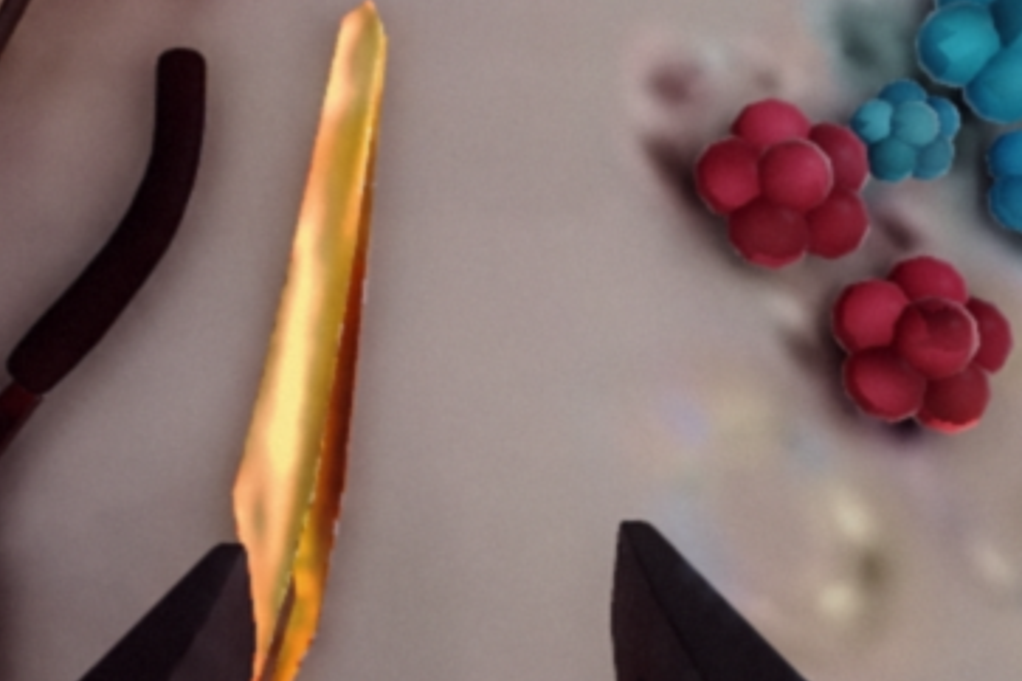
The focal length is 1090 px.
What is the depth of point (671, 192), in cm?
18.3
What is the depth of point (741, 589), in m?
0.166
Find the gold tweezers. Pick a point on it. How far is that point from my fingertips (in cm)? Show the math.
Where the fingertips would meet: pixel (432, 577), depth ≈ 11.3 cm
Gold tweezers: pixel (280, 460), depth ≈ 16.7 cm
Ahead = object depth − fingertip depth = 16.7 − 11.3 = 5.4 cm
Right of the fingertips ≈ -2.4 cm
Down from the fingertips ≈ -0.3 cm
Distance = √(ahead² + right² + down²) = √(5.4² + (-2.4)² + (-0.3)²) = 5.9 cm
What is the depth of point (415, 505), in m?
0.170
